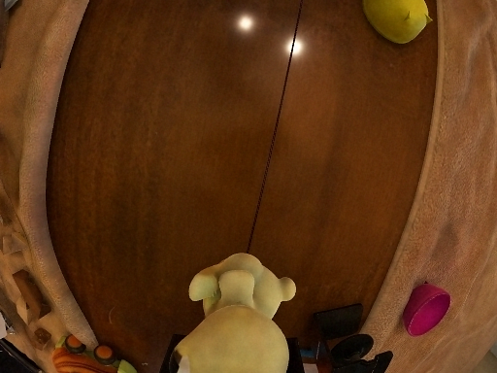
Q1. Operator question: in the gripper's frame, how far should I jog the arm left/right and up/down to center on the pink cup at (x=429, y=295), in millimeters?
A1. The gripper should go 180 mm to the right and 46 mm down.

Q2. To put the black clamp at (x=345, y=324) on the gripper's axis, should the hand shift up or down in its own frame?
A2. In the tool frame, pointing straight at the black clamp at (x=345, y=324) requires the gripper to move down.

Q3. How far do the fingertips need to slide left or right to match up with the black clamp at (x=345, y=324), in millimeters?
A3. 106 mm to the right, roughly.

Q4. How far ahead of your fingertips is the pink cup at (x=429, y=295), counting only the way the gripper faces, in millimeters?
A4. Approx. 62 mm.

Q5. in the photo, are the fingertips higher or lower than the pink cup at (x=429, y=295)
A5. In the photo, the fingertips appear lower than the pink cup at (x=429, y=295).

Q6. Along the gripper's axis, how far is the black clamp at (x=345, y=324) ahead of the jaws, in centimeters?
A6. 9.1 cm more.

